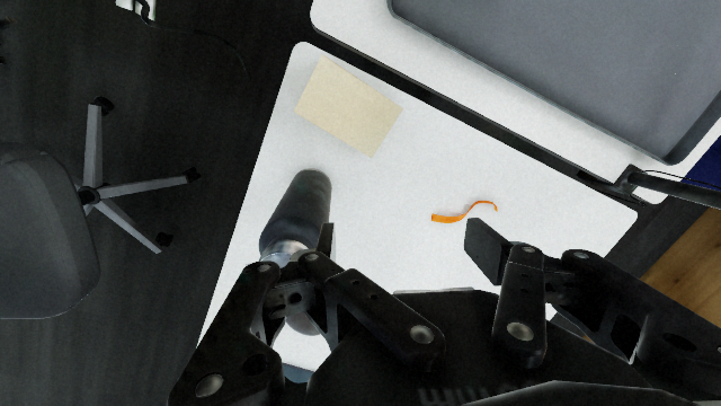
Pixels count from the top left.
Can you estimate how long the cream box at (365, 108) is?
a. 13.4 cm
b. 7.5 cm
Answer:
a.
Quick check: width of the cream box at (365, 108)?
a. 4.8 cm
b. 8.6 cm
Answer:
b.
